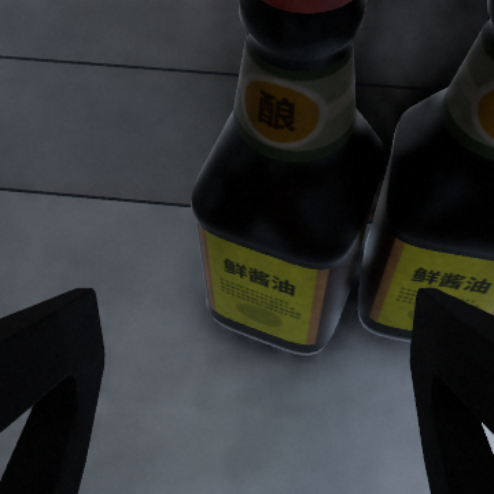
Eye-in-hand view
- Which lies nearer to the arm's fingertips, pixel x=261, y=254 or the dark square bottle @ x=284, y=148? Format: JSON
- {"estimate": "dark square bottle @ x=284, y=148"}
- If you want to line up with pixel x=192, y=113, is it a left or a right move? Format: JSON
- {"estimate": "left"}
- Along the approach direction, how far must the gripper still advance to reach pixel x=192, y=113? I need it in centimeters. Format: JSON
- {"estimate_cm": 18.8}
